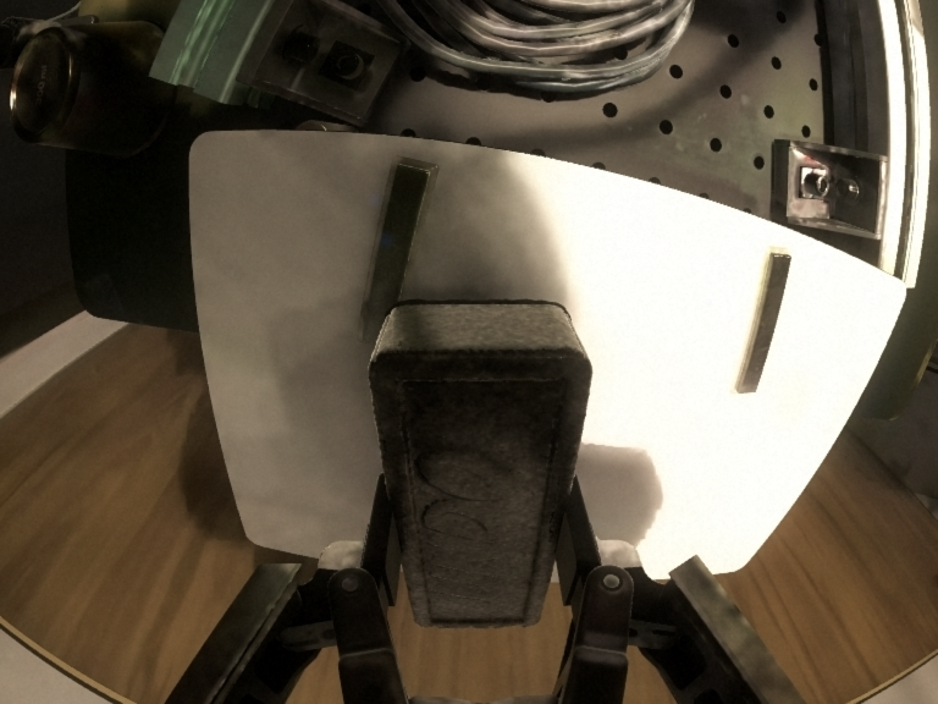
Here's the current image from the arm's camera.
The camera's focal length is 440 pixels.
In the wrist camera image, pointing straight at the dark cup at pixel (66,78) requires the gripper to move up.
Along where the gripper points, the separation between its tips and the grey cable coil at pixel (531,77) is 6 cm.
To line up with the dark cup at pixel (66,78), the gripper must shift left.
The lateral and vertical move bringing the gripper in line with the grey cable coil at pixel (531,77) is 2 cm right and 13 cm up.
Depth-wise, along the approach, the dark cup at pixel (66,78) lies in front of the fingers by 2 cm.
